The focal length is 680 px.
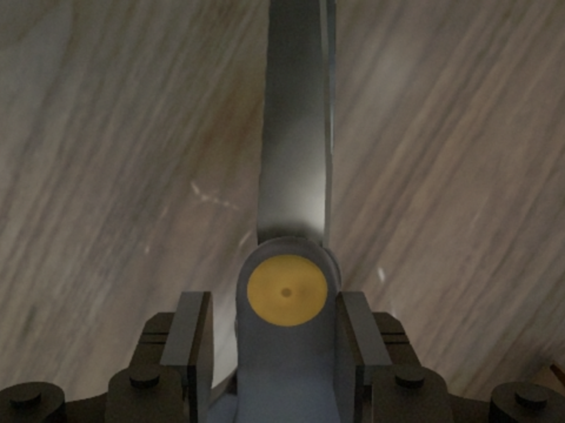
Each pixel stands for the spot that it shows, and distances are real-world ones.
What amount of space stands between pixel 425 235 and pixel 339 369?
0.393ft

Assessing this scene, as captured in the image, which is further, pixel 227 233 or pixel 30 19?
pixel 227 233

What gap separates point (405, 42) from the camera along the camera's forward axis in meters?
0.233

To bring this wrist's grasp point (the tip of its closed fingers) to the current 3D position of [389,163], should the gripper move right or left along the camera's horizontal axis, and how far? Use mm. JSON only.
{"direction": "right", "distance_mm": 40}

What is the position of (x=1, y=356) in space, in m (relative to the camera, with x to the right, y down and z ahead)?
(-0.108, 0.056, 0.257)

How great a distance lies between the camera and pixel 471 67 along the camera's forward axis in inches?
9.31

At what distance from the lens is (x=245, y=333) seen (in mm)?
151

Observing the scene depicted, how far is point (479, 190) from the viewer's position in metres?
0.250

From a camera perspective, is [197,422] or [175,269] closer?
[197,422]

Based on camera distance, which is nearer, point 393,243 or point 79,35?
point 79,35

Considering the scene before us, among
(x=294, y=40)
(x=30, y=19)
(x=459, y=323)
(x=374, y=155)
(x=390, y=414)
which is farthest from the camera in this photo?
(x=459, y=323)

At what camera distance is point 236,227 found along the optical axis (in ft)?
0.814

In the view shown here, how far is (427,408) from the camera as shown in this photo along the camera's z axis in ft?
0.349

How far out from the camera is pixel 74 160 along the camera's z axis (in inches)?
9.34

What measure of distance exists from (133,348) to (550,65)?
183 mm

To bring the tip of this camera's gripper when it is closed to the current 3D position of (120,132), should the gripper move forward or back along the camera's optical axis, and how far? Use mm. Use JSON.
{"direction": "forward", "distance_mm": 82}

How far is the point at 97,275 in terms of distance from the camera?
25.0 centimetres

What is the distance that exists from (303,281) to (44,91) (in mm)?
132

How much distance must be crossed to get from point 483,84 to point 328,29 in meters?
0.116

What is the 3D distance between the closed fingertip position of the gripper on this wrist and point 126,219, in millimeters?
110

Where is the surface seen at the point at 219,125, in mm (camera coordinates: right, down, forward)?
(-22, -30, 237)

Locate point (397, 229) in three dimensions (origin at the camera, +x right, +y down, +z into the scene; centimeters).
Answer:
(4.2, 0.7, 25.2)

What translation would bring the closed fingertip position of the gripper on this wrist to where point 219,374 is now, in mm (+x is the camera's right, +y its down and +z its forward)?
(-22, 34, 112)

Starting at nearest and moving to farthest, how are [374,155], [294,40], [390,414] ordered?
[390,414] < [294,40] < [374,155]

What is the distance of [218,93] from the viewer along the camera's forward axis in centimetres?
23.4

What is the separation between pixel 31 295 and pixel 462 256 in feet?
0.530

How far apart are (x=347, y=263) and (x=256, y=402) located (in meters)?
0.106
